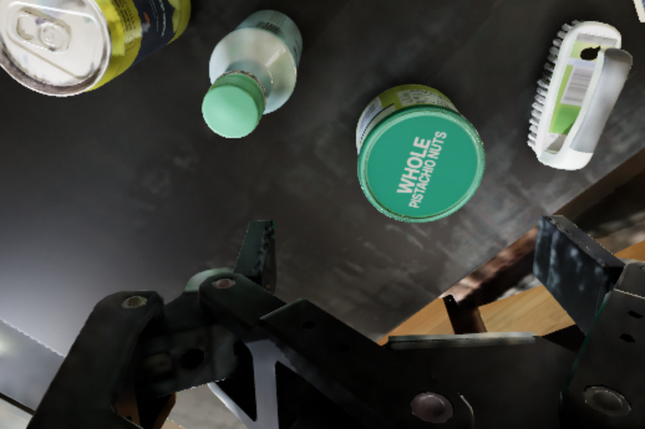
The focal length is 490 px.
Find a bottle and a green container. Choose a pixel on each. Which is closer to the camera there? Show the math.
Bottle: pixel (272, 61), depth ≈ 25.7 cm
Green container: pixel (445, 158), depth ≈ 33.5 cm
Depths: 25.7 < 33.5
Answer: bottle
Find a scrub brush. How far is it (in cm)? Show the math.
Location: (578, 69)
Edge pixels: (547, 165), (604, 23)
Size in the image = √((604 - 547)² + (165 - 23)²) = 153 px
Real size ≈ 10.3 cm
Distance = focal length · real size / size in the image = 490 · 10.3 / 153 = 33.0 cm
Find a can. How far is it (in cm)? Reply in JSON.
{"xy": [98, 18], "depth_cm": 21.9}
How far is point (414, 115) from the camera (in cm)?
32.1
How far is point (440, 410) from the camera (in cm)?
6.8
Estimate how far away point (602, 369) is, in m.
0.077
